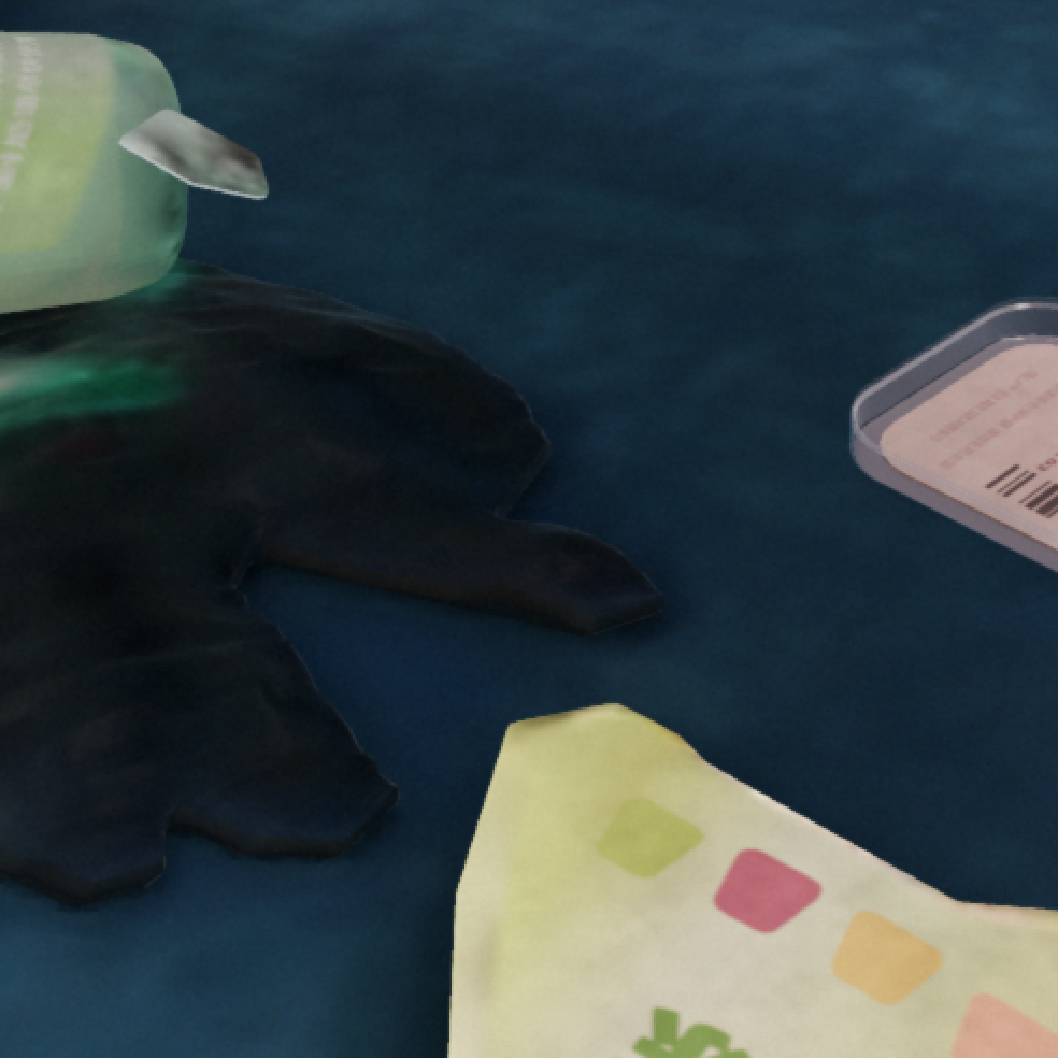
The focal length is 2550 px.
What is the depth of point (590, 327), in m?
0.520
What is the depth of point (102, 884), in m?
0.370
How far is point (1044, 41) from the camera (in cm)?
65.5
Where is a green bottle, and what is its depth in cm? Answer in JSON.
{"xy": [67, 179], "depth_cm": 45.4}
